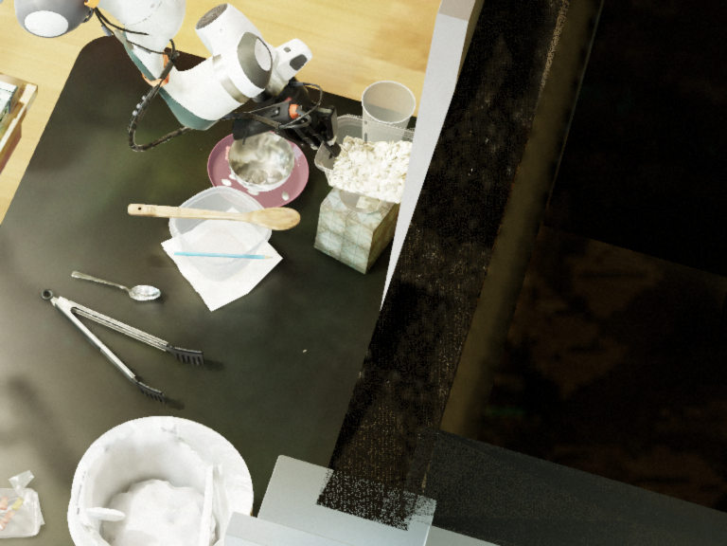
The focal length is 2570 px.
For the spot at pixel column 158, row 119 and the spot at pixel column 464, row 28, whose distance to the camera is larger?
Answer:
Probably the spot at pixel column 158, row 119.
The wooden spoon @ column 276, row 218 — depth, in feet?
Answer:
Maybe 14.9 ft.
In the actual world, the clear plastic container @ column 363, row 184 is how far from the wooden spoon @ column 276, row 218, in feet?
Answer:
Best guess: 0.6 ft.
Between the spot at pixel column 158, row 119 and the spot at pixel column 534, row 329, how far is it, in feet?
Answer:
About 3.5 ft, straight-line.
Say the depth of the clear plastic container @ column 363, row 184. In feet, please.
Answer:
Roughly 14.6 ft.
